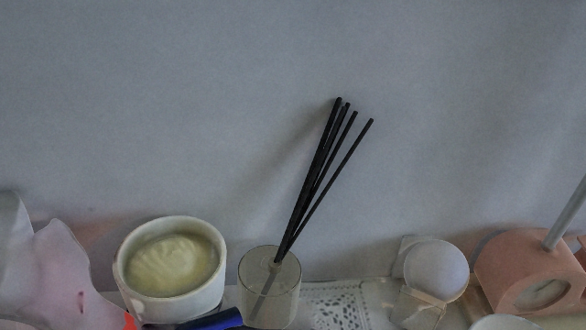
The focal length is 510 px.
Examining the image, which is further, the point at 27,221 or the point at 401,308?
the point at 401,308

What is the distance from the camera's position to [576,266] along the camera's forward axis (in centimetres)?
51.0

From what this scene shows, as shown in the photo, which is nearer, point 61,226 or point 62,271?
point 62,271

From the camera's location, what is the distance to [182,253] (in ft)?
1.466

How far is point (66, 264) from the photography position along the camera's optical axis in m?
0.412

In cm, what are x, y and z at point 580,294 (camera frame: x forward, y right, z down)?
(53.7, 30.4, 13.7)

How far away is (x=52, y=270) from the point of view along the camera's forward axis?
1.317ft

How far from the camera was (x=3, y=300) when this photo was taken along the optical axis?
14.49 inches

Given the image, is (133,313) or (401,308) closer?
(133,313)

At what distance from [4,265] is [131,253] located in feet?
0.340

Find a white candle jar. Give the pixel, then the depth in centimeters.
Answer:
[180, 289], 43.0 centimeters

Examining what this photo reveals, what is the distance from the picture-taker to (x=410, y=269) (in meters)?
0.527

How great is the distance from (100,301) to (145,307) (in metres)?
0.036

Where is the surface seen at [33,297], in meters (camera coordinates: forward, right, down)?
(0.380, -0.195, 0.099)

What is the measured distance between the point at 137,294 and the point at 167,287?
0.087 feet

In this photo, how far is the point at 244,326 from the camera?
47.9 centimetres

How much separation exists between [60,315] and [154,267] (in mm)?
82

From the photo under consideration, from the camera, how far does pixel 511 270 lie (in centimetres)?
51.2
